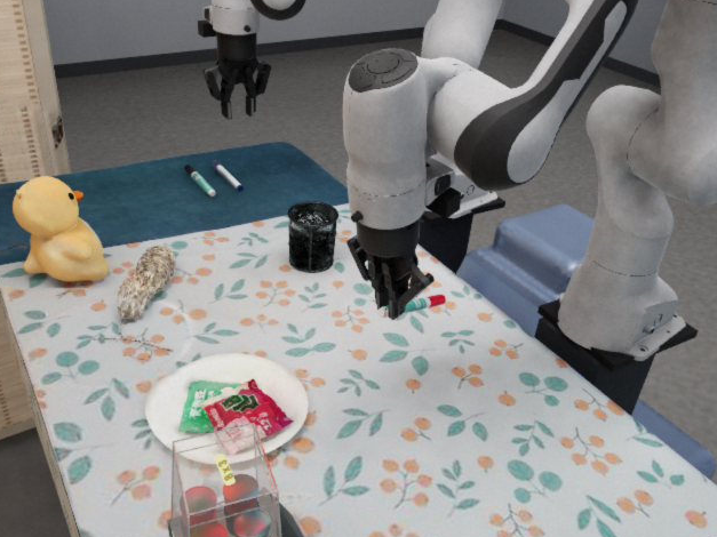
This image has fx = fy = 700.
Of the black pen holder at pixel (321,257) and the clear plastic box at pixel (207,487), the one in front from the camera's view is the clear plastic box.
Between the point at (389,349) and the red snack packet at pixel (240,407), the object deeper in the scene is the point at (389,349).
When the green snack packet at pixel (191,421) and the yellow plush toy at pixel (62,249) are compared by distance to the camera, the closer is the green snack packet.
